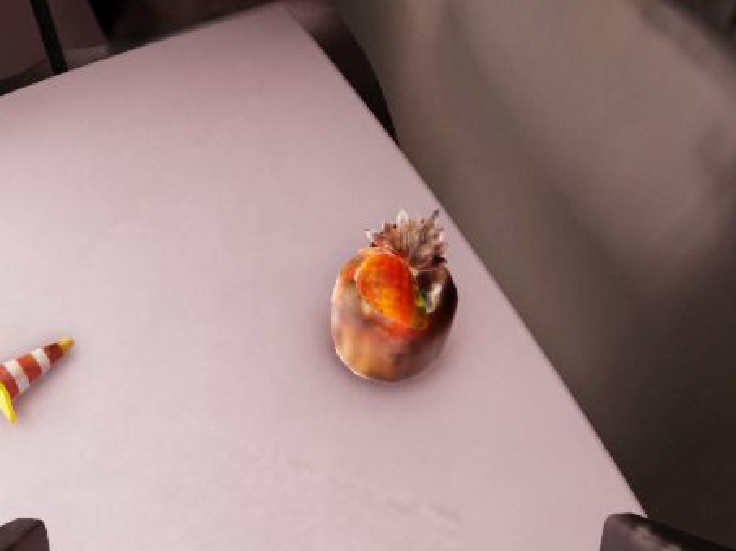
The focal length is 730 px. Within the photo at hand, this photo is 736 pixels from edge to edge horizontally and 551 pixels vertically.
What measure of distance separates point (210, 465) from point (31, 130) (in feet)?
0.796

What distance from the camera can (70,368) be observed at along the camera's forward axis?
12.98 inches

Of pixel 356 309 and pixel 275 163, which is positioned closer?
pixel 356 309

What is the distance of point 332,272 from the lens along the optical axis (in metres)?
0.370

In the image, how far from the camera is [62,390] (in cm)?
32.3

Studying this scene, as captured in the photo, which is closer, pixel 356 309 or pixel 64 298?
pixel 356 309

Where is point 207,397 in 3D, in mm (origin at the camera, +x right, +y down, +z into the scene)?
(-75, 56, 329)

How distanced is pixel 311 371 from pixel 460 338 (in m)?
0.076

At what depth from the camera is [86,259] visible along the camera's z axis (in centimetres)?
36.3

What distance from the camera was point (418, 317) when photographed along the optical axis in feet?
0.977

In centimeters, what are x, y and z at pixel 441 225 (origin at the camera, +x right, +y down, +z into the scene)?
(4.0, -2.7, 39.2)

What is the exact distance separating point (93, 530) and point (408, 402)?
157 millimetres

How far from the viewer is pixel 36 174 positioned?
0.390m

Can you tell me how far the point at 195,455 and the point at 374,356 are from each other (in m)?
0.092

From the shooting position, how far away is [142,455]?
0.310m

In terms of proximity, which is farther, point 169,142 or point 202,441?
point 169,142

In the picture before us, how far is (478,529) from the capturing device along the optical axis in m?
0.307

